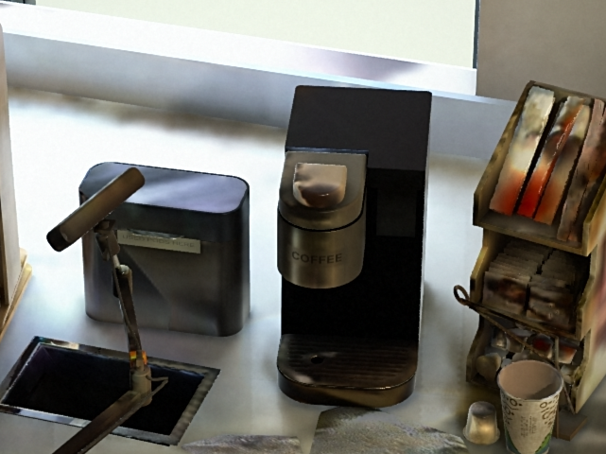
Give the depth of the coffee machine near (367, 306) relative to the camera. Report lengths in meters.
3.47
Give the depth of the coffee pod relative to the camera. Report lengths in meters.
3.35
Give the depth of the paper cup near (526, 429) relative to the camera. Report lengths in meters.
3.29
The coffee machine near (367, 306) to the coffee pod near (482, 433), how far? Report lengths in meters.
0.26
What size is the coffee machine near (367, 306) along its longest edge? Report lengths in meters.
0.46
